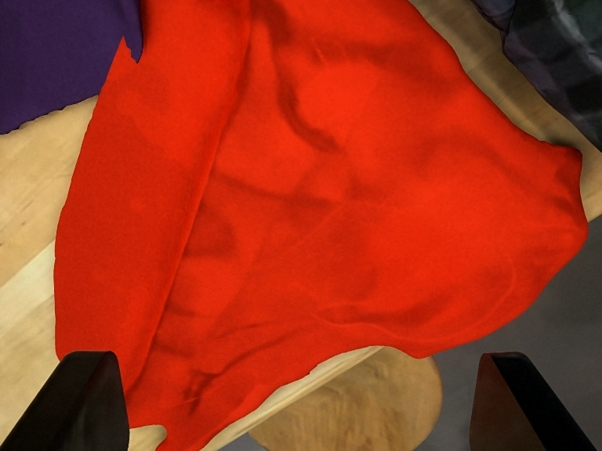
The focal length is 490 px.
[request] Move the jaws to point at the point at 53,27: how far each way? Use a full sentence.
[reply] To face the point at 53,27 head-on, the hand should translate 5 inches to the left and 2 inches up.
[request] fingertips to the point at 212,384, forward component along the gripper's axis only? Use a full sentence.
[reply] Measured along the approach axis, the fingertips are short of the point at 212,384 by 8 inches.
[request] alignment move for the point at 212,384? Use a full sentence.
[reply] The gripper is lined up with the point at 212,384 once it moves 2 inches to the left and 7 inches down.
